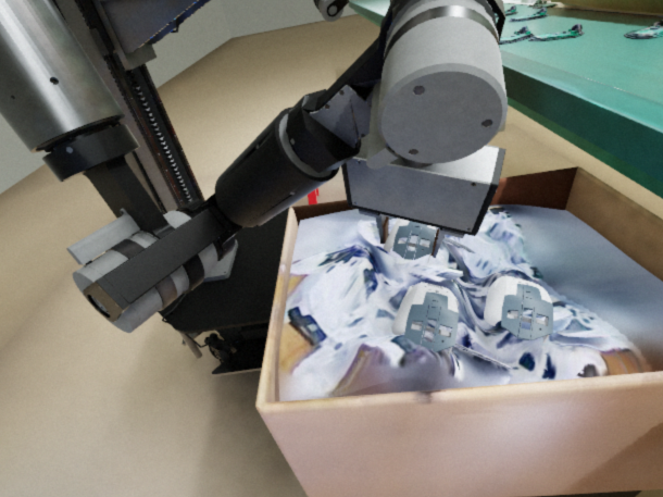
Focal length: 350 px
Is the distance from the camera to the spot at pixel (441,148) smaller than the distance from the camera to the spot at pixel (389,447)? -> yep
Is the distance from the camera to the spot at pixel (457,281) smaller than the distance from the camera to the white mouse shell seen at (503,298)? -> nope
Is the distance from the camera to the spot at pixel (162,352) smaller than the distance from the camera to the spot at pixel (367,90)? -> nope
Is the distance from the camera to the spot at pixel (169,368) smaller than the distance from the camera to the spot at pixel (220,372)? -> nope
